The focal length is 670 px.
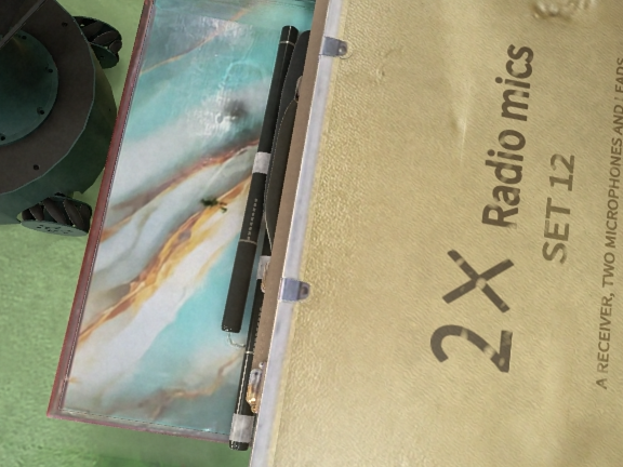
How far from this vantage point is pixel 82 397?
2.337 ft

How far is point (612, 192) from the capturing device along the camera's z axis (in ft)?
1.763

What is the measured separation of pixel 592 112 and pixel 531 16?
97 mm

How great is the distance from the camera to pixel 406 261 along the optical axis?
51.2 cm

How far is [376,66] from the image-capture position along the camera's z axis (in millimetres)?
543

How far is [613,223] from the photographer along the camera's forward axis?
0.532 m

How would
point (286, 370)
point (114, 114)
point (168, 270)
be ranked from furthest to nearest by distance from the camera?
point (114, 114) → point (168, 270) → point (286, 370)

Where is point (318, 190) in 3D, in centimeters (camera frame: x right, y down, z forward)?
(0.6, -3.3, 51.8)

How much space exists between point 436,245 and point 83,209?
1093 mm

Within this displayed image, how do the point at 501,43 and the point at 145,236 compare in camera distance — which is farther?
the point at 145,236

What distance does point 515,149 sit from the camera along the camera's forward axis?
21.18 inches

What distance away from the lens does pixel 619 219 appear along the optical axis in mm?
533

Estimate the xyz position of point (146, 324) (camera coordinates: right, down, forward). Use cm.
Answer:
(-18.0, 10.0, 73.3)

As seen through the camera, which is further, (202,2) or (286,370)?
(202,2)

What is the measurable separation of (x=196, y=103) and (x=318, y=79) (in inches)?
11.46

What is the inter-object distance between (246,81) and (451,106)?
0.331m

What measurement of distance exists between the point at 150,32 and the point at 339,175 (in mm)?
401

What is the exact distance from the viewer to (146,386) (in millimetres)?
720

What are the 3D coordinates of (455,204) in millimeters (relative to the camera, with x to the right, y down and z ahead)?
(114, -23, 524)

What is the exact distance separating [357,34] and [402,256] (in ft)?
0.617

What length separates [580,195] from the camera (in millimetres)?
535

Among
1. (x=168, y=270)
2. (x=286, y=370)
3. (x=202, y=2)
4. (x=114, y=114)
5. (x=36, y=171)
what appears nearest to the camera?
(x=286, y=370)

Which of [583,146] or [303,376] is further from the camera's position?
[583,146]
